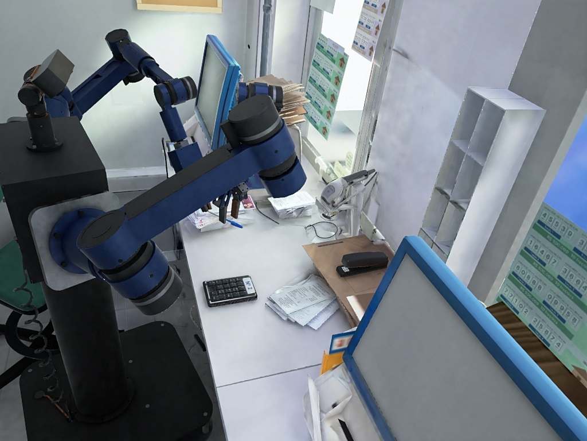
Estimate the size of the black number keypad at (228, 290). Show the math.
Real size ≈ 14.1 cm
Edge pixels: (204, 294), (254, 286)
Apparent size = √((254 − 204)² + (294 − 286)²) = 51 px
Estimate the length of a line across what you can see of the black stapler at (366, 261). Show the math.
Real size ≈ 15.4 cm
Edge pixels: (336, 267), (387, 257)
Apparent size = √((387 − 336)² + (267 − 257)²) = 52 px
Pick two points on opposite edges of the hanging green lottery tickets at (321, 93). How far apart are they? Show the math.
Real size ≈ 34.4 cm
Edge pixels: (313, 126), (334, 41)
Apparent size = √((334 − 313)² + (126 − 41)²) = 88 px
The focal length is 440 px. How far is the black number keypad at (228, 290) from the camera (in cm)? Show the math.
Distance from the camera = focal length × real size ÷ apparent size = 440 × 14.1 ÷ 51 = 121.6 cm
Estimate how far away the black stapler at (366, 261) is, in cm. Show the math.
Distance from the camera = focal length × real size ÷ apparent size = 440 × 15.4 ÷ 52 = 130.3 cm
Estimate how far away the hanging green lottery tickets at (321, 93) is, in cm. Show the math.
Distance from the camera = focal length × real size ÷ apparent size = 440 × 34.4 ÷ 88 = 172.0 cm
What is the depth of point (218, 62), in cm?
140.4
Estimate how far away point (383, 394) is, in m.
0.691
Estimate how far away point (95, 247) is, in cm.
63.2
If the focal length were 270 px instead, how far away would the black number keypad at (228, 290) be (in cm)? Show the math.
Distance from the camera = focal length × real size ÷ apparent size = 270 × 14.1 ÷ 51 = 74.6 cm
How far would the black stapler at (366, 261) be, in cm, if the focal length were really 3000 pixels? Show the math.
Distance from the camera = focal length × real size ÷ apparent size = 3000 × 15.4 ÷ 52 = 888.5 cm
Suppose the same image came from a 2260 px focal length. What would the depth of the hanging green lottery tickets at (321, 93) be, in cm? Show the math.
Distance from the camera = focal length × real size ÷ apparent size = 2260 × 34.4 ÷ 88 = 883.5 cm
